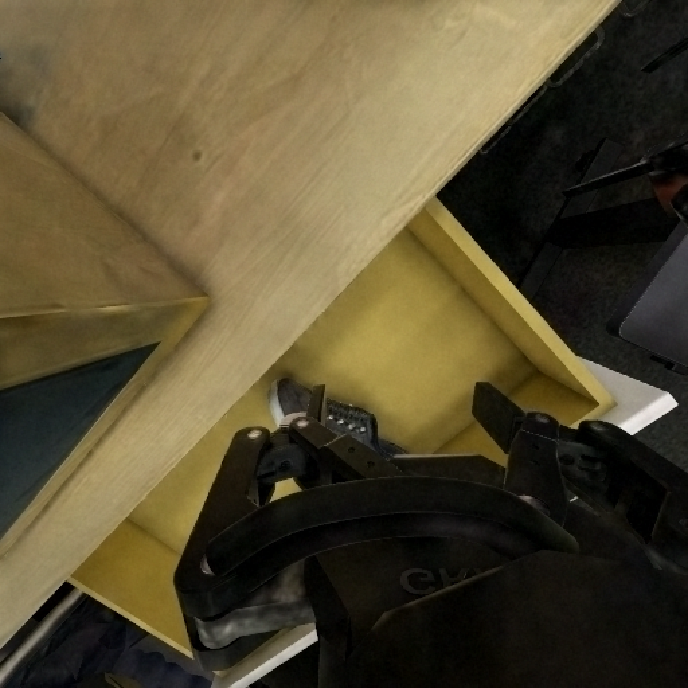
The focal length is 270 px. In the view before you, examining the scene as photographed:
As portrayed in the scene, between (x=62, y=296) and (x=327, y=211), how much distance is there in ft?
0.476

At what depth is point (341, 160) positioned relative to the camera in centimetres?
17.6

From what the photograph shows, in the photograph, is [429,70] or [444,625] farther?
[429,70]

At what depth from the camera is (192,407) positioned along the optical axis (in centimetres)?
23.1

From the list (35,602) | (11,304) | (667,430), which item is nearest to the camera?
(11,304)

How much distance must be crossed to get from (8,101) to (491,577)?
0.334 m

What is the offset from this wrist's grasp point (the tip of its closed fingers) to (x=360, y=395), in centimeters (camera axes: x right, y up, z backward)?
(-0.7, -4.9, -22.9)

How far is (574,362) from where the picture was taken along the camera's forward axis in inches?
10.71

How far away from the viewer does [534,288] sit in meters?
0.921

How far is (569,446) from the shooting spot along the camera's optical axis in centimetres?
10.7

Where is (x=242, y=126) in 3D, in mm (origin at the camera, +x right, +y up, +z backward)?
(-65, 139, -173)

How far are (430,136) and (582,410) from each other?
312mm

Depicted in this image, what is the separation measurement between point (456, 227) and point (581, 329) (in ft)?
3.757

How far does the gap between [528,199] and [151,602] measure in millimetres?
1407

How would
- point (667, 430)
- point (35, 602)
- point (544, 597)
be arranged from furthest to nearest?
point (667, 430) → point (35, 602) → point (544, 597)

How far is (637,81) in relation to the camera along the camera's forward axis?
0.831 meters

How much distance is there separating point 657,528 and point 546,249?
3.487 ft

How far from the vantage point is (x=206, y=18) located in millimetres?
159

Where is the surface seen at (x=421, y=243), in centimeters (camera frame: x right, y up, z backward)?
(9.7, 12.6, -34.0)

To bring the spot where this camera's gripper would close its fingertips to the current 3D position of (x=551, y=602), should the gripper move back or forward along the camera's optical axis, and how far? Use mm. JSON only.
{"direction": "back", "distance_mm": 137}

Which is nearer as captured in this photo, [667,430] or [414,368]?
[414,368]

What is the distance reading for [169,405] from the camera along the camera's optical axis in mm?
231

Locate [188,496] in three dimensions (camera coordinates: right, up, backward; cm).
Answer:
(-26.7, -26.3, -46.6)

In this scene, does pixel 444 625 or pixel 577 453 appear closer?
pixel 444 625

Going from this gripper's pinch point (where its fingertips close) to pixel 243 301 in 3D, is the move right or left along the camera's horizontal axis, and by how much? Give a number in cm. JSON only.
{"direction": "left", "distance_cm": 10.8}

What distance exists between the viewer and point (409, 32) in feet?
0.514

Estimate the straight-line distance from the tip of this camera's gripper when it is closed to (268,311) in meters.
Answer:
0.109
